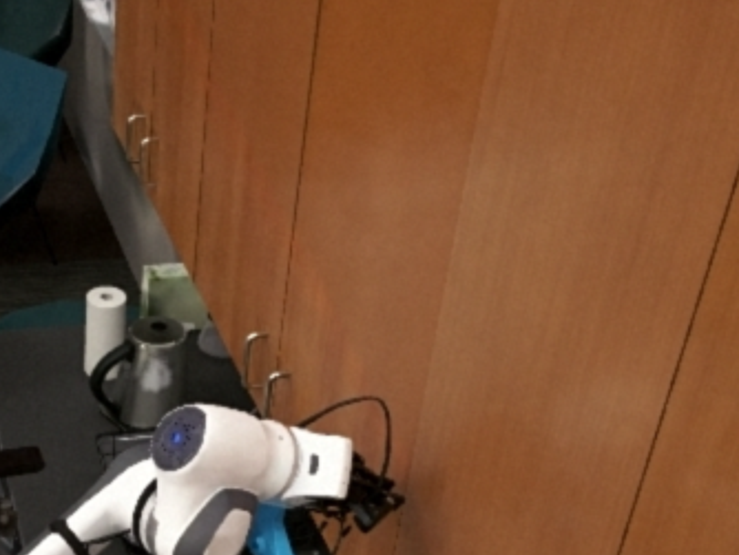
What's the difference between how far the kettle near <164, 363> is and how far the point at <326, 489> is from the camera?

Approximately 1.38 meters.

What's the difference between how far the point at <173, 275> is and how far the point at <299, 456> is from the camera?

Approximately 1.74 meters.

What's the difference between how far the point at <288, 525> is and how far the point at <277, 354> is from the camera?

Approximately 0.52 meters.

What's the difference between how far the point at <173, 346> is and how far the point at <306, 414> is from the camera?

Approximately 0.85 meters.

